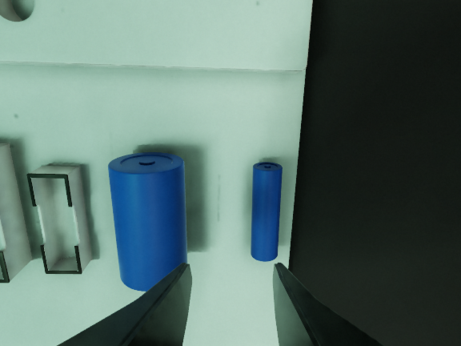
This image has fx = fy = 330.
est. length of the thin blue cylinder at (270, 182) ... 51 millimeters.
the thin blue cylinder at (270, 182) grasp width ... 14 millimeters.
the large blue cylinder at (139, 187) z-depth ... 136 millimeters.
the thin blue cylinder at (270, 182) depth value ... 157 millimeters.
